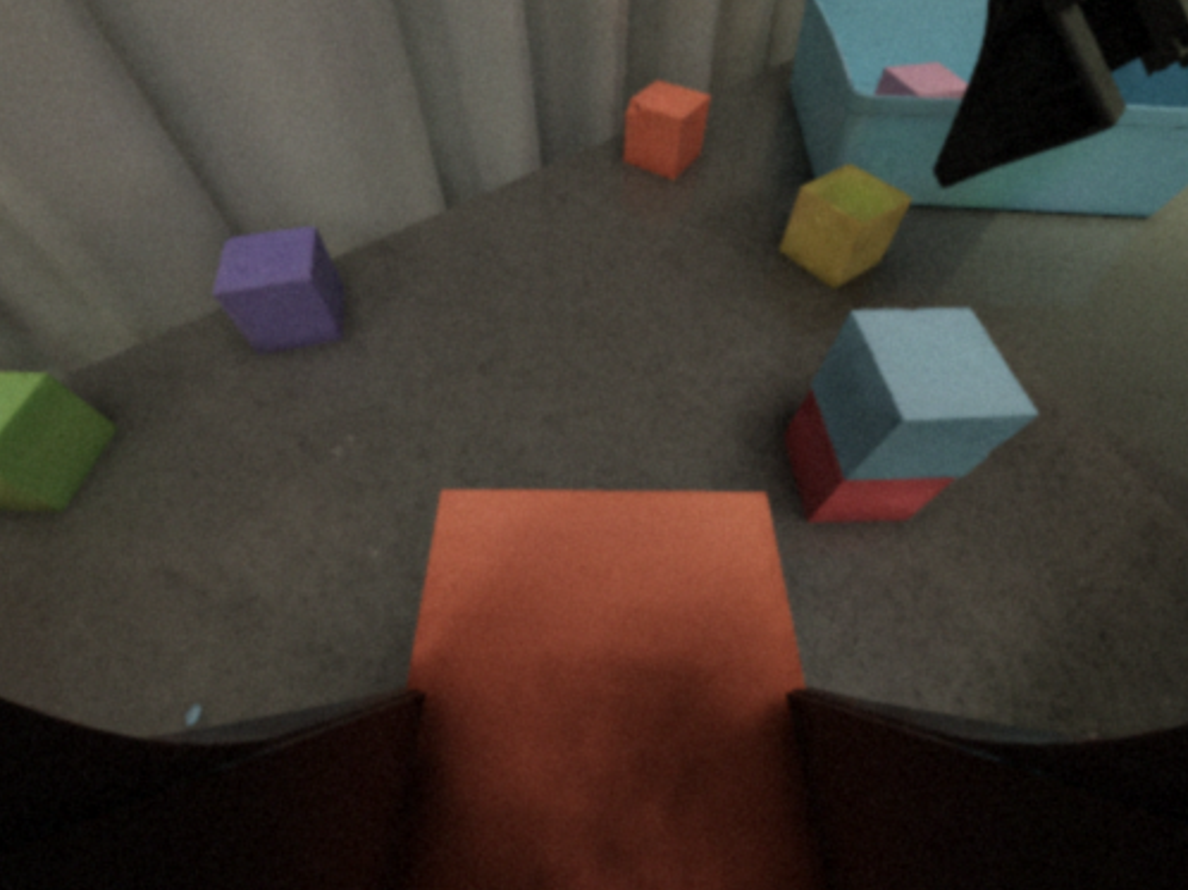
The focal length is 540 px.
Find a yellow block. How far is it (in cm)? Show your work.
Position in the image: (828, 230)
Endpoints: (794, 202), (887, 249)
Size in pixels = √((887 - 794)² + (249 - 202)²) = 104 px
Real size ≈ 8.9 cm
Distance from the camera = focal length · real size / size in pixels = 540 · 8.9 / 104 = 46.2 cm
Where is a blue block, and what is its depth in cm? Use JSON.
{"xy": [957, 399], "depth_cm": 23.2}
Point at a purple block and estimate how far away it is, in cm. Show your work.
Position in the image: (273, 270)
Endpoints: (217, 300), (343, 282)
Size in pixels = √((343 - 217)² + (300 - 282)²) = 127 px
Real size ≈ 8.9 cm
Distance from the camera = focal length · real size / size in pixels = 540 · 8.9 / 127 = 37.8 cm
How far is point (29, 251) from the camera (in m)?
0.342
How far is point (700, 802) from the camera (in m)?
0.075
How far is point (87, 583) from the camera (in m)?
0.302
